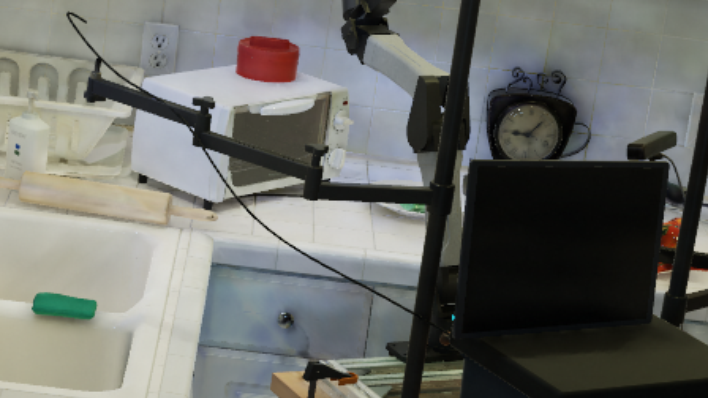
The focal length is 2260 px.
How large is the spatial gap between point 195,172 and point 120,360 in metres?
0.629

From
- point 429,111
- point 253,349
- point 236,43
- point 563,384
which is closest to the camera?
point 563,384

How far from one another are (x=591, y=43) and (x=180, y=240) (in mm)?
1060

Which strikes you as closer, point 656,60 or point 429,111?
point 429,111

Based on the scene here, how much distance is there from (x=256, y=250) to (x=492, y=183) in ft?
2.733

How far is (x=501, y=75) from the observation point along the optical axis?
15.089 ft

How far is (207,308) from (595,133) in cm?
99.9

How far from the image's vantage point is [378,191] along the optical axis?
3.384 meters

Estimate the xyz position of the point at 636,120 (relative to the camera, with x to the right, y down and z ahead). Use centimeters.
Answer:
(57.6, -16.0, 463.2)

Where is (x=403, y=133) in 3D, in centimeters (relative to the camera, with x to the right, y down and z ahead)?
(10.2, -13.4, 463.2)

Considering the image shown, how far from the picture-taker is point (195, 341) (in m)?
3.532

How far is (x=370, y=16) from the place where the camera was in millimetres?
3973

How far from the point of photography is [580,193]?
3.390 m

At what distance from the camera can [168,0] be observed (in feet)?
14.908

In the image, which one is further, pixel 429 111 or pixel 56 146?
pixel 56 146

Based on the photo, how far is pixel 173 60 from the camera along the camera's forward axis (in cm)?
457.6

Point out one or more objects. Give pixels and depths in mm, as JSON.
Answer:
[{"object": "wooden rolling pin", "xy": [90, 201], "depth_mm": 4037}, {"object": "black dial instrument", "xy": [508, 131], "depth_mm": 4572}, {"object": "laptop", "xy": [588, 294], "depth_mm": 3439}]

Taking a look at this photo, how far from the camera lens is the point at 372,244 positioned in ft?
13.498
